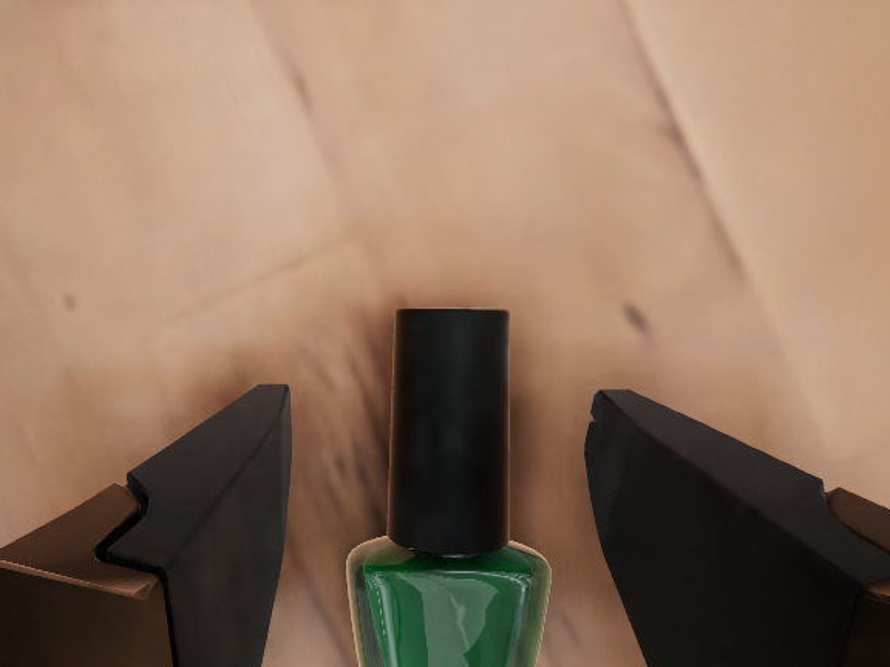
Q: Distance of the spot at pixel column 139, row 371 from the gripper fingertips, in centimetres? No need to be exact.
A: It's 4 centimetres.
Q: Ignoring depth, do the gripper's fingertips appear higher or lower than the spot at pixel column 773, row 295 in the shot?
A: In the shot, the gripper's fingertips appear lower than the spot at pixel column 773, row 295.
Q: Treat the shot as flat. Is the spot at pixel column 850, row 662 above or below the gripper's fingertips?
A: In the shot, the spot at pixel column 850, row 662 is below the gripper's fingertips.
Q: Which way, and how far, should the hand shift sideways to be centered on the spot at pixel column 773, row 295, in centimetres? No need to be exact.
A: It's 5 centimetres right.
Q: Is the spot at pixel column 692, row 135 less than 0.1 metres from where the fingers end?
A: Yes
